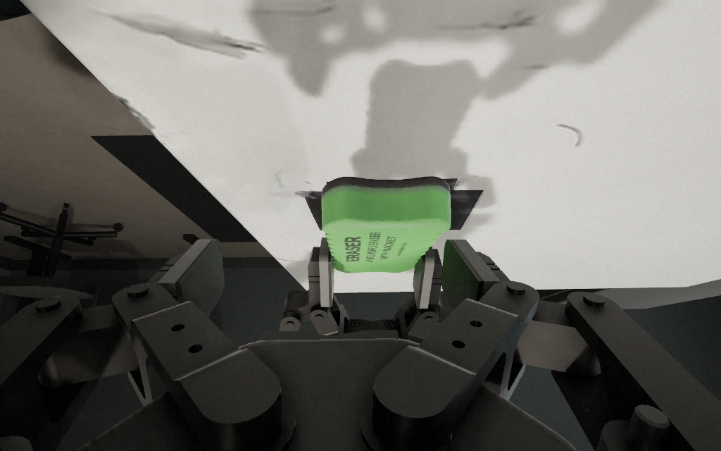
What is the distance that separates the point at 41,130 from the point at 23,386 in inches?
76.32

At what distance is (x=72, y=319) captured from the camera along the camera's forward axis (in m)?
0.092

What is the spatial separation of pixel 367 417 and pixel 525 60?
0.600 ft

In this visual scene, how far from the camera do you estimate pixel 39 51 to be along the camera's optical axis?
3.771 feet

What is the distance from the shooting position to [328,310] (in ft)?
0.769

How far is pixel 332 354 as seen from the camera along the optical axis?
3.17 inches

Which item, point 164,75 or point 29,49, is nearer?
point 164,75

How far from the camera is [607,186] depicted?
32.4 centimetres

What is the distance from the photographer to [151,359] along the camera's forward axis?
0.074 m

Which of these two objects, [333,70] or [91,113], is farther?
[91,113]

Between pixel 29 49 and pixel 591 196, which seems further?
pixel 29 49

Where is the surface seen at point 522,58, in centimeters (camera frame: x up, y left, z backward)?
(8.0, -7.8, -18.5)

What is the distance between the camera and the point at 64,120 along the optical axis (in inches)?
58.22

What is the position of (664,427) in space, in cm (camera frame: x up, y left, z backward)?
(-3.3, -5.0, -6.4)

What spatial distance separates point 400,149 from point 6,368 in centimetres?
22.7

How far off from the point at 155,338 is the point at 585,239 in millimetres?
504

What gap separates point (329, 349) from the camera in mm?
82
